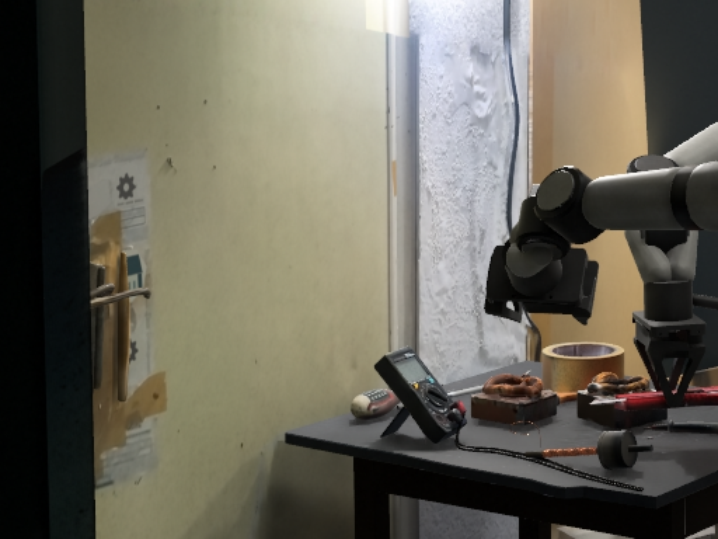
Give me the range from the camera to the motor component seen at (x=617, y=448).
Close to 322 centimeters.
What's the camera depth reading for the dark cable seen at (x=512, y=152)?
Roughly 377 centimeters.
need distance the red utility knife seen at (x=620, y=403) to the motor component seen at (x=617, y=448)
Just about 11 centimeters.
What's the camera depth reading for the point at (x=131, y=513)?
326 centimeters.
